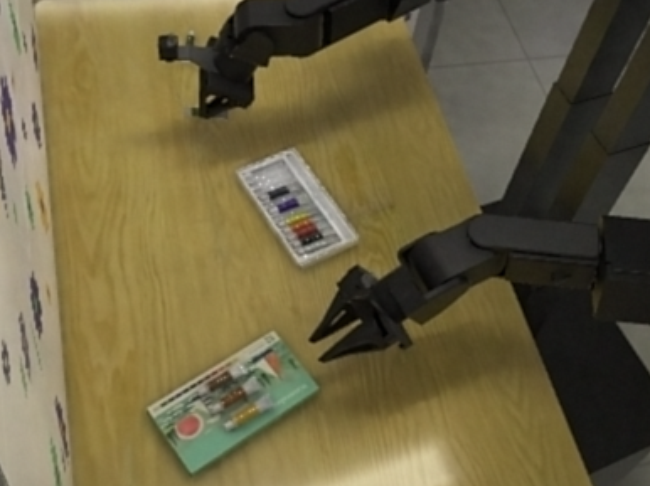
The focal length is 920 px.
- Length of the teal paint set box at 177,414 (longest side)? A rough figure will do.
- It measures roughly 0.2 m.
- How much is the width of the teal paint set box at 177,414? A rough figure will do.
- 0.1 m wide.
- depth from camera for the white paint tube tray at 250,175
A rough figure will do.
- Around 1.3 m.
